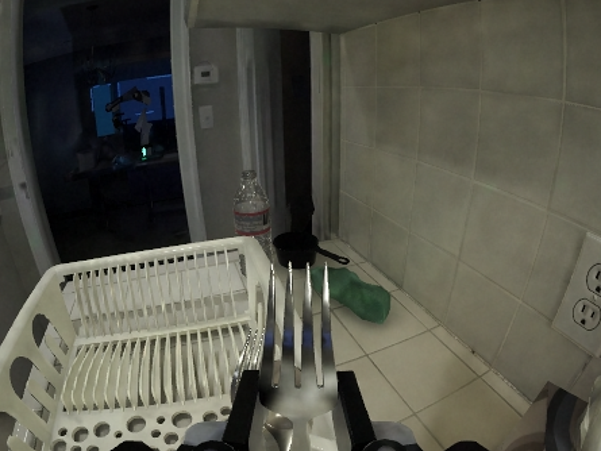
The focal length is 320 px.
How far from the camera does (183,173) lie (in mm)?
1488

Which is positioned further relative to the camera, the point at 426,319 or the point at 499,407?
the point at 426,319

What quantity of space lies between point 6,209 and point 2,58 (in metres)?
0.77

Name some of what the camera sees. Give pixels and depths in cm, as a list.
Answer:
- silver utensil (286, 389): 9.0 cm
- white dish rack (84, 373): 31.7 cm
- black pan (291, 249): 67.4 cm

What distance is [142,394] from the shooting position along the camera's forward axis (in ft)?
0.95

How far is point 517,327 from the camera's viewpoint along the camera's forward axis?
30.8cm

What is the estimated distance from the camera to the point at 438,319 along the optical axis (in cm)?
45.0

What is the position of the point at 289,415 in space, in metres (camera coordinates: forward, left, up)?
(0.098, 0.004, -0.065)

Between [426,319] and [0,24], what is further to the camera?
[0,24]

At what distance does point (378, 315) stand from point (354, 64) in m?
0.44

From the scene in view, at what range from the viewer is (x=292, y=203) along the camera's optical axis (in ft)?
2.21

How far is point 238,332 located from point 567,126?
18.92 inches

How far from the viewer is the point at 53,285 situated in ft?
1.20

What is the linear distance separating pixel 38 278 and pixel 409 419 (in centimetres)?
189.3

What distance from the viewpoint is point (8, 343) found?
231 mm

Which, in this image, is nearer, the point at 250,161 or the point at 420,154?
the point at 420,154

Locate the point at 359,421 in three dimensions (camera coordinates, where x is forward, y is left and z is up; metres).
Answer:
(0.076, -0.017, -0.054)

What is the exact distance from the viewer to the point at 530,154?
0.27m
